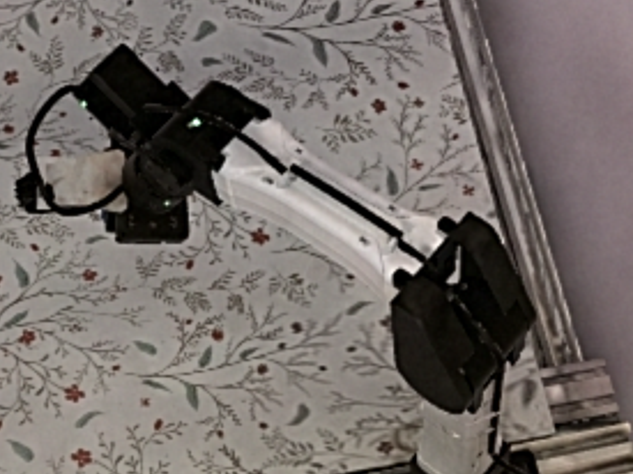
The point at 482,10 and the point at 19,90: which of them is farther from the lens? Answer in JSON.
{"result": "point at 482,10"}
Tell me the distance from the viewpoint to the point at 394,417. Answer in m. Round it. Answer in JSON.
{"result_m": 1.3}
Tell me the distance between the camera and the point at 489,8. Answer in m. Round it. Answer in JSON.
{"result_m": 1.6}
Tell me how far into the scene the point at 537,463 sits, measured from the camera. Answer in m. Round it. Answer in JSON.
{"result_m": 1.3}
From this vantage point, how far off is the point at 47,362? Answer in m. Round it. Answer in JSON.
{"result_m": 1.3}
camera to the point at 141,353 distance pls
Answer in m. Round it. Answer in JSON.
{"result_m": 1.3}
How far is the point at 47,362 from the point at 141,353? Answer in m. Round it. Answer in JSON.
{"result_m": 0.1}
